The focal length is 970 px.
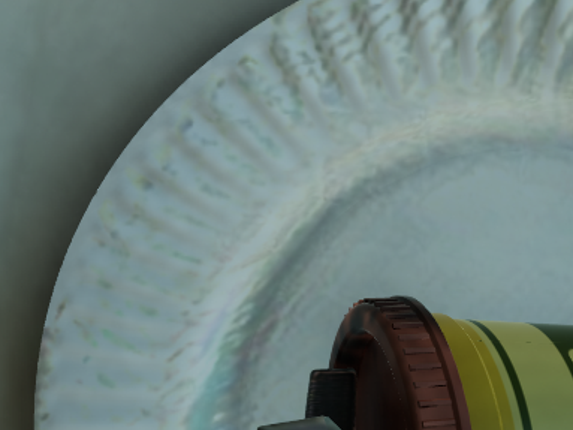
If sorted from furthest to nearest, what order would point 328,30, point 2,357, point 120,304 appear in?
point 2,357
point 120,304
point 328,30

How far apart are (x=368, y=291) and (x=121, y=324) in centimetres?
5.3

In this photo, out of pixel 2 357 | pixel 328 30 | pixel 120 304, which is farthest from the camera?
pixel 2 357

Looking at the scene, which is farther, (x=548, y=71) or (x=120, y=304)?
(x=120, y=304)

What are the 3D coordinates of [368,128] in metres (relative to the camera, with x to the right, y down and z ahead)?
(0.016, -0.017, 0.192)

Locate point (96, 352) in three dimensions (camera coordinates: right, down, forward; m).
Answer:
(-0.040, 0.029, 0.207)

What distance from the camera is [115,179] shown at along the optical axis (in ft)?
0.637

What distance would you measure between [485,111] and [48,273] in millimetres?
103

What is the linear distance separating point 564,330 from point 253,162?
0.233 feet

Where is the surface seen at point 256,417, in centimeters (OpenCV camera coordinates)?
(-0.7, 4.6, 22.4)

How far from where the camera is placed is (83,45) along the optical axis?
0.677 feet

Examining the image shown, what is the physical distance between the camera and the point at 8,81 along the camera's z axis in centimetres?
21.0

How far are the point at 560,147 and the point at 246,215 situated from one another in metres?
0.066

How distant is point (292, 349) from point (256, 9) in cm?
7.5

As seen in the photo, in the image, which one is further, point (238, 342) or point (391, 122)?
point (238, 342)

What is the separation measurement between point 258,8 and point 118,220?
0.169 ft

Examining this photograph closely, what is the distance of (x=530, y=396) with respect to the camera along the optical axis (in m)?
0.139

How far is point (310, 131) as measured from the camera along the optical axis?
192mm

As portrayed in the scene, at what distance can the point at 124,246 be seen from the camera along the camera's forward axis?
0.199 m

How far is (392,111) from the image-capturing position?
0.190 meters

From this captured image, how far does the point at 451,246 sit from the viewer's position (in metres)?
0.207

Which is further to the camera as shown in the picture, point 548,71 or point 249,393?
point 249,393

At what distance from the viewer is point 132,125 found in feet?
0.688
